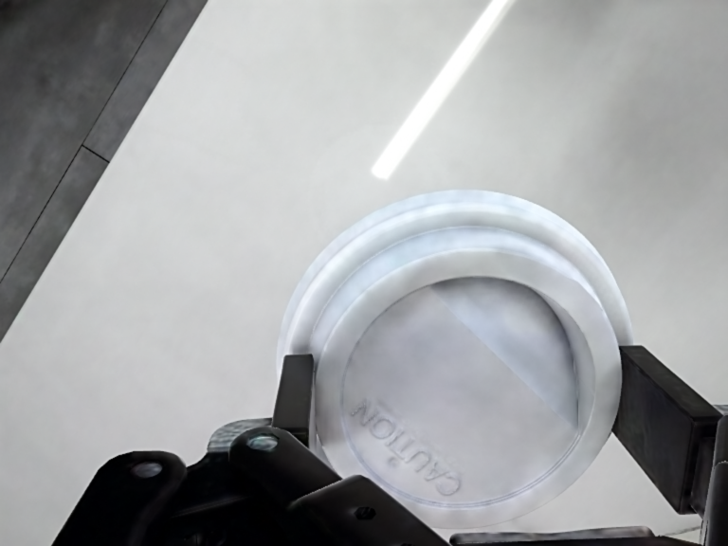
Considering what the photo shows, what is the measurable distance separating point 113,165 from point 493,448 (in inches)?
7.78

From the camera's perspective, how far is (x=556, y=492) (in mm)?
160

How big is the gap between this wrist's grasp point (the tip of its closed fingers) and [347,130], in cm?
13.8

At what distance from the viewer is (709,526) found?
0.085 meters

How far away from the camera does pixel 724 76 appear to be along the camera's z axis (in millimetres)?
274

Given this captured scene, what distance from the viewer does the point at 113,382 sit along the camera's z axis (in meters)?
0.299

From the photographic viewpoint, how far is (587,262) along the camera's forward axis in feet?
0.506

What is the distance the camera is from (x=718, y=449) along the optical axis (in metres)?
0.108

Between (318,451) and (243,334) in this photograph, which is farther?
(243,334)

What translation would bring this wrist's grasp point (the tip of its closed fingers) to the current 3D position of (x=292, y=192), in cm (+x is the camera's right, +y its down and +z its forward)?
(-5.4, -6.0, 11.1)

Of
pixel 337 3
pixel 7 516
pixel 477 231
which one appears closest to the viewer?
pixel 477 231

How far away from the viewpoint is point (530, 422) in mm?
156

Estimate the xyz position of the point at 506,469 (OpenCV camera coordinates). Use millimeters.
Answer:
(35, 48, 160)

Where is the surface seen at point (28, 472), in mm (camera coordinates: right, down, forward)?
(-160, 95, 309)

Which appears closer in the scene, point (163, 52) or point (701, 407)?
point (701, 407)

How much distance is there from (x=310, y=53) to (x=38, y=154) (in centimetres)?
100.5

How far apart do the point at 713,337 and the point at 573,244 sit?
19.7 cm

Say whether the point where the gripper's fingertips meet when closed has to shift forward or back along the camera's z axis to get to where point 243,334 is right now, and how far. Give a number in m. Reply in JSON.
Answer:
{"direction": "forward", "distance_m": 0.128}

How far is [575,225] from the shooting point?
0.289 meters

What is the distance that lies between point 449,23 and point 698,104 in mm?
112

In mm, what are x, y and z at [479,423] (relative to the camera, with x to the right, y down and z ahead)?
(28, 36, 155)

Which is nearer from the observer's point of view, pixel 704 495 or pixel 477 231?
pixel 704 495

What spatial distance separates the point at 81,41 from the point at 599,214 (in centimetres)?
102.0

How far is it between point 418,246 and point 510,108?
0.151m

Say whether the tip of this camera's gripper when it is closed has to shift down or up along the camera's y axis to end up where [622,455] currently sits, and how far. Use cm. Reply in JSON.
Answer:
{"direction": "down", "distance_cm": 6.6}

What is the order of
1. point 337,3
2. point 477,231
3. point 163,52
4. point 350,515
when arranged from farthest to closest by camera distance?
point 163,52 > point 337,3 > point 477,231 > point 350,515

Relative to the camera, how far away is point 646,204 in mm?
288
